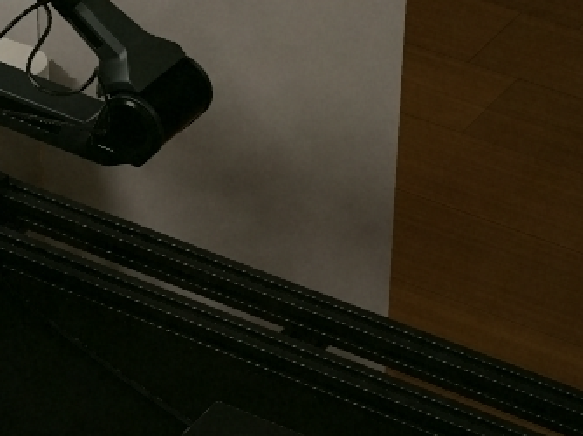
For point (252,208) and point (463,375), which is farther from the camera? Point (252,208)
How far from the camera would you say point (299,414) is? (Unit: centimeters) About 240 cm
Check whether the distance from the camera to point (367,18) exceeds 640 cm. No
